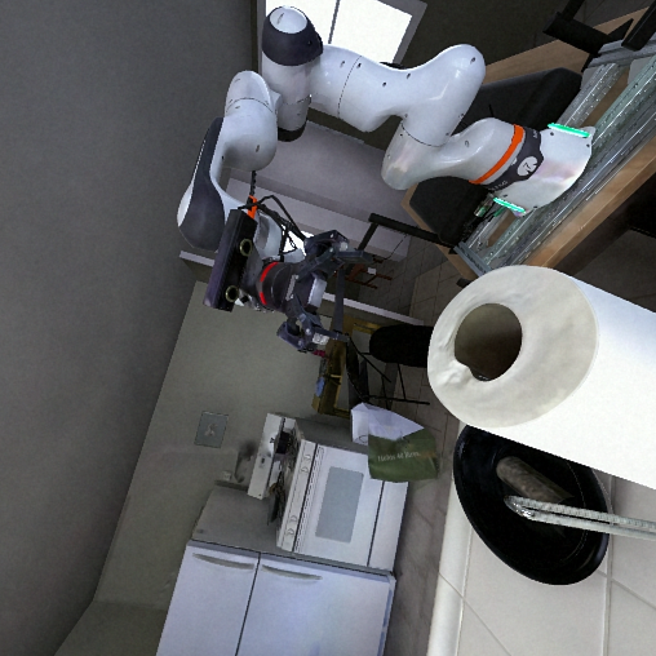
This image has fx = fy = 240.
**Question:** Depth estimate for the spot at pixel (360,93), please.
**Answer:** ~533 mm

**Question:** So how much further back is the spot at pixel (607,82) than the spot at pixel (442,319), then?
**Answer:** ~480 mm

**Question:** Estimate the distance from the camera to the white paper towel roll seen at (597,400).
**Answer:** ~103 mm

